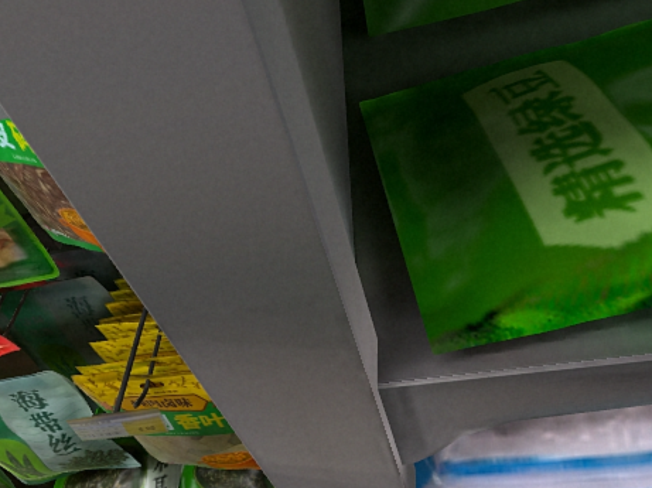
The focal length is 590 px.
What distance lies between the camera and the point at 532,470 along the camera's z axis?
33.9 cm

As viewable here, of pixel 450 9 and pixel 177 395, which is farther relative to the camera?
pixel 177 395

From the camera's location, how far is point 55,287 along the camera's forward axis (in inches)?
27.84

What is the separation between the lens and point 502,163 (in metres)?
0.277

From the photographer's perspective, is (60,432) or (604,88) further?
(60,432)

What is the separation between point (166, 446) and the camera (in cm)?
65.6

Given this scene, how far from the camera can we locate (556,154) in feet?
0.879

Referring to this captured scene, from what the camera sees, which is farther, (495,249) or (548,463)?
(548,463)

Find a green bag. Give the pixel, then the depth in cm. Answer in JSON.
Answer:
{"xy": [628, 139], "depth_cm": 25.9}

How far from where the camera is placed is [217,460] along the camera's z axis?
0.668 metres

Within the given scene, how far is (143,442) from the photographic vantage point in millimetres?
665

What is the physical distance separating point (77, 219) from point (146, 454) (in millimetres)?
508

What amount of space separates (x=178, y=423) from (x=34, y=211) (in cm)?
28.3

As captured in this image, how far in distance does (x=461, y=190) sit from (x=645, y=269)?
84mm

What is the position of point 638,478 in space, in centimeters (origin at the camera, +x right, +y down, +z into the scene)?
(17.1, 12.9, 33.5)

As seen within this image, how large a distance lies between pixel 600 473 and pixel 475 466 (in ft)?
0.219

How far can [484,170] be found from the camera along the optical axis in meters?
0.280

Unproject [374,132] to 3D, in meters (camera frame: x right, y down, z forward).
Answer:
(0.027, -0.064, 0.337)
